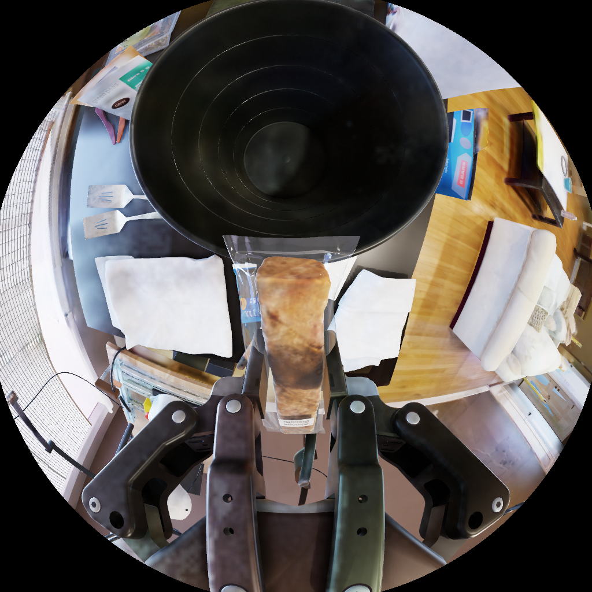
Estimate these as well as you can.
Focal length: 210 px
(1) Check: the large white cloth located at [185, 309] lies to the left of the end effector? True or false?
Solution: True
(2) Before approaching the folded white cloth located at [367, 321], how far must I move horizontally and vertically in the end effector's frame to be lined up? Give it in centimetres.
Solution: Right 16.9 cm and down 22.2 cm
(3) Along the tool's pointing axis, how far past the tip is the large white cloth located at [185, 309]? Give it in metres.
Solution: 0.291 m
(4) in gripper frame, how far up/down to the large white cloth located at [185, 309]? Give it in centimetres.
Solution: Down 18.1 cm
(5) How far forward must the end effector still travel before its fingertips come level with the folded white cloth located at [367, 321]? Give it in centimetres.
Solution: 30.1 cm
